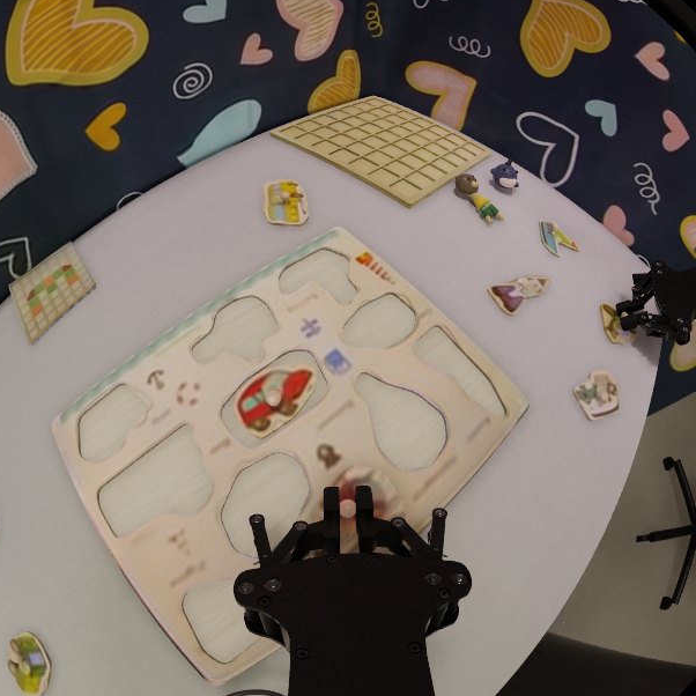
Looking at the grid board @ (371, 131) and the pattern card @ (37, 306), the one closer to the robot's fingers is the pattern card.
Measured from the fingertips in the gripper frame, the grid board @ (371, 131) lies 4.9 cm to the right, 28.5 cm up and 32.6 cm forward.
